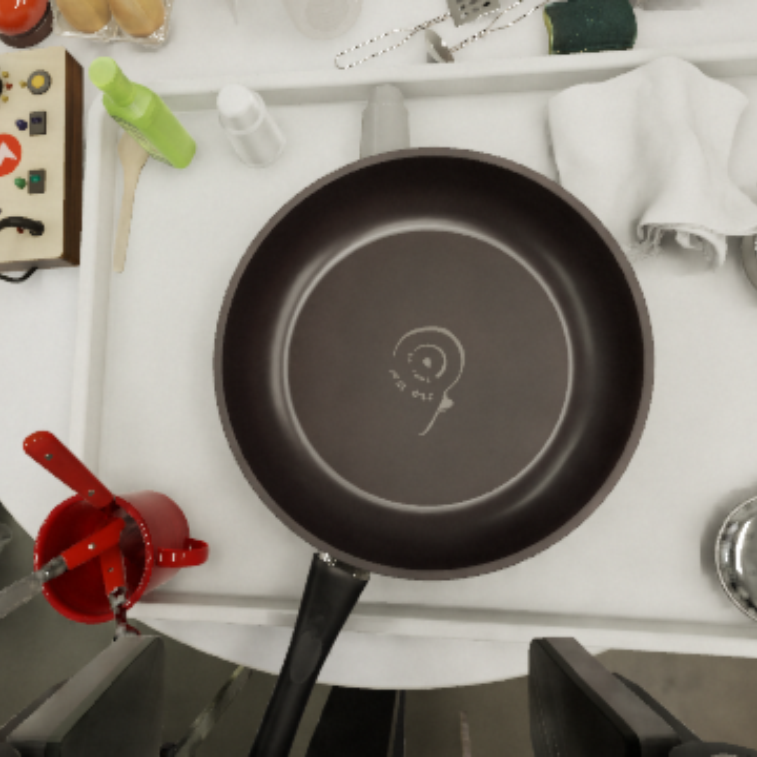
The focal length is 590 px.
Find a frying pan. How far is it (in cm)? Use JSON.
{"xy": [440, 406], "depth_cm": 47.0}
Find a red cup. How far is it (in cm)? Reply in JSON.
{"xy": [165, 556], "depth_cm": 43.0}
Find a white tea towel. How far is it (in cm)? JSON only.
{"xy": [629, 137], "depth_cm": 44.9}
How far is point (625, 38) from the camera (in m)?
0.474
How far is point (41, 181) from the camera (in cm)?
51.5
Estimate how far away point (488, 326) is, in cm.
47.1
